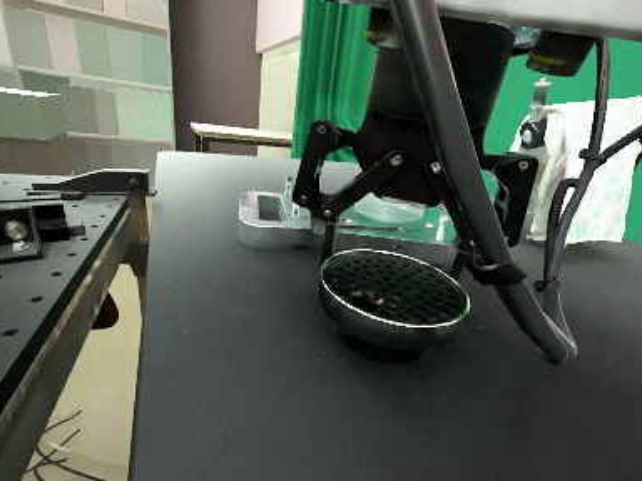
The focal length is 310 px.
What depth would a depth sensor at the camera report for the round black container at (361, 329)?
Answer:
15.8 centimeters
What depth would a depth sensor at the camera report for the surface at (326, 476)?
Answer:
11.8 centimeters
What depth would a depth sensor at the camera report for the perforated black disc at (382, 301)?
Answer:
17.2 centimeters
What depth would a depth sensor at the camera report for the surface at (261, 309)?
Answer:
20.9 centimeters
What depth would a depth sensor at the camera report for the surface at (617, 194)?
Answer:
35.6 centimeters
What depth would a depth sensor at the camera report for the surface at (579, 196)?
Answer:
17.5 centimeters
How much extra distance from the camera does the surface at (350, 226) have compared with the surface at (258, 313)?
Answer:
11.6 centimeters
